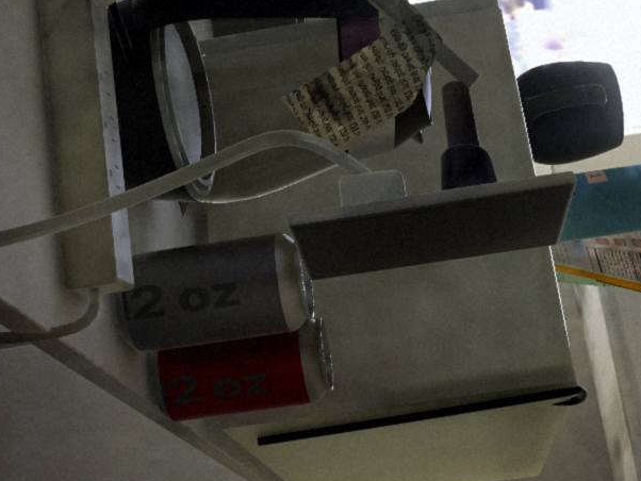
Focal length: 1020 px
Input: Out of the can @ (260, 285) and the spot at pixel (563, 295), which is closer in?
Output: The can @ (260, 285)
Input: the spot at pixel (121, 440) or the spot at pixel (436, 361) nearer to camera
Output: The spot at pixel (436, 361)
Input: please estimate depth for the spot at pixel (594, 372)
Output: 2305 mm
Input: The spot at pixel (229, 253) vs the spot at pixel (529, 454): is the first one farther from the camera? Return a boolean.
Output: False
